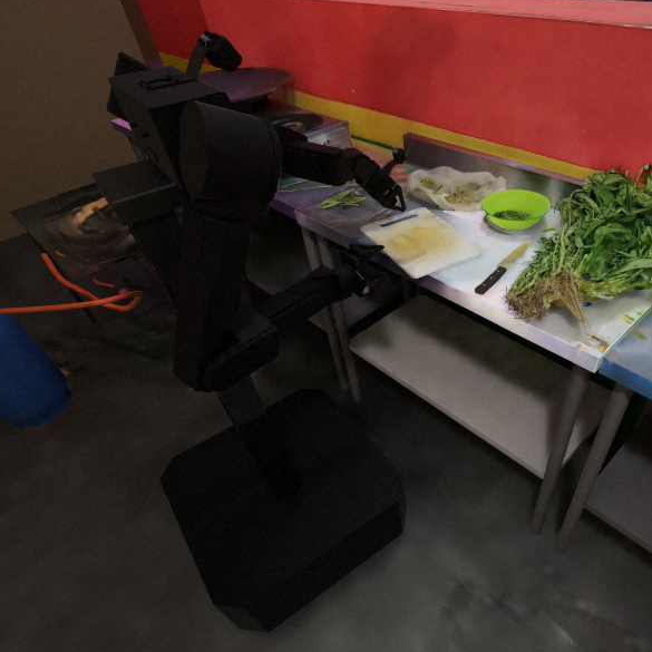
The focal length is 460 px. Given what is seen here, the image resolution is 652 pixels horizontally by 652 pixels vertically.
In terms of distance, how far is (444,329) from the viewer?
1.74 meters

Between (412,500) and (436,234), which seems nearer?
(436,234)

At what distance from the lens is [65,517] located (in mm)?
1815

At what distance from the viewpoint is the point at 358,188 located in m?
1.55

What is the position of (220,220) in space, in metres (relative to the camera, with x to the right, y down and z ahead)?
(-0.138, -0.147, 0.741)

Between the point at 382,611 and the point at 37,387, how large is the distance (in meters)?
1.69

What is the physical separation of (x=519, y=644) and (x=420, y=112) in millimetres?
1683

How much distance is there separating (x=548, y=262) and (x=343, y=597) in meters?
1.14

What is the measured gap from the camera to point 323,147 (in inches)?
47.54

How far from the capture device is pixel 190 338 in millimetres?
848

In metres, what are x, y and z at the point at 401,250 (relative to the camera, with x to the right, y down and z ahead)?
(0.213, -0.188, 1.190)

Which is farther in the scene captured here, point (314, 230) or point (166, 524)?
point (166, 524)

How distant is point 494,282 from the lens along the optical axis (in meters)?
1.01

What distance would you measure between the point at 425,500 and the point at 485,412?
0.41 metres

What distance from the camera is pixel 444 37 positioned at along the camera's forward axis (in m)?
1.38

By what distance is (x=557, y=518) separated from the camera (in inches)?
52.88
